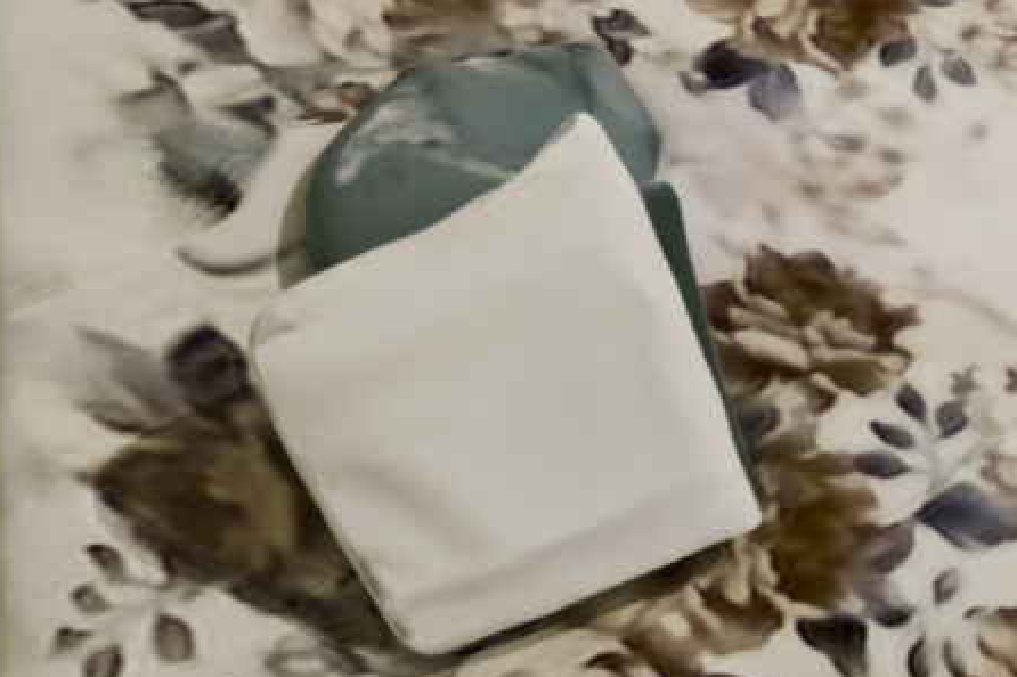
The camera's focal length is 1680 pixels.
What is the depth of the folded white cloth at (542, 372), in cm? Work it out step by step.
True size: about 25.2 cm
Endpoints: (299, 474), (688, 312)
Size in the image = sqrt((688 - 299)^2 + (474 - 312)^2) = 421 px
Depth = focal length * true size / size in the image = 1680 * 25.2 / 421 = 100.6 cm
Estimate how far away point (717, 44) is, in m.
1.25
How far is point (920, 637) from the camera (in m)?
0.99
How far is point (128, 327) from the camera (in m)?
1.11
